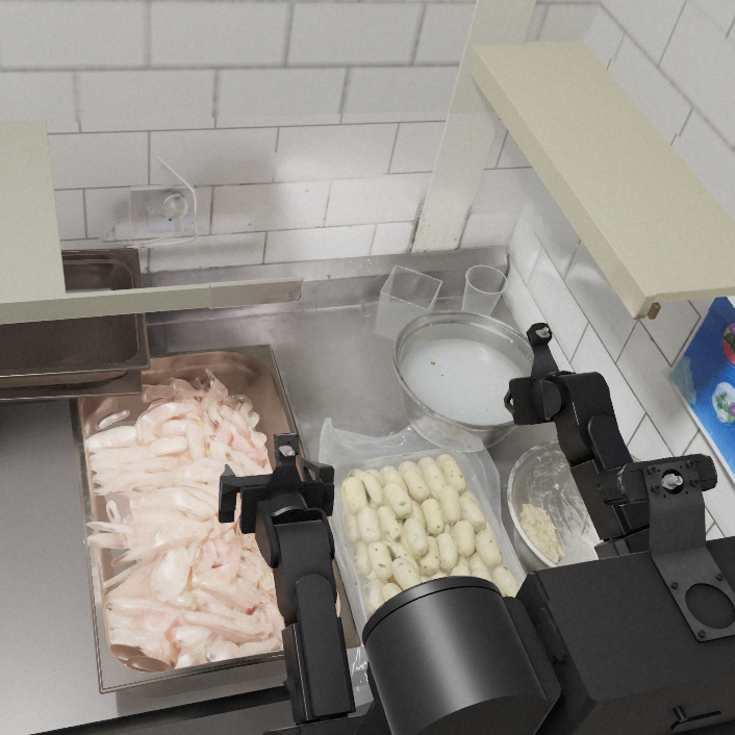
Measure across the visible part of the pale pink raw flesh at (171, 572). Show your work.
Physical size ≈ 7.1 cm
Edge pixels: (158, 599), (184, 548)
Apparent size = √((184 − 158)² + (599 − 548)²) = 57 px
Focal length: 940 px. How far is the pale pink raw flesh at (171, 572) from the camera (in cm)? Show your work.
Depth = focal length × physical size ÷ apparent size = 940 × 7.1 ÷ 57 = 117.1 cm
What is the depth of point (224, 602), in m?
1.235
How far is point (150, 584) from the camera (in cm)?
121.5
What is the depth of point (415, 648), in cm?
70.4
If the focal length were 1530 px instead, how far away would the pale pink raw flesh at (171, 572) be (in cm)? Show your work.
Depth = focal length × physical size ÷ apparent size = 1530 × 7.1 ÷ 57 = 190.6 cm
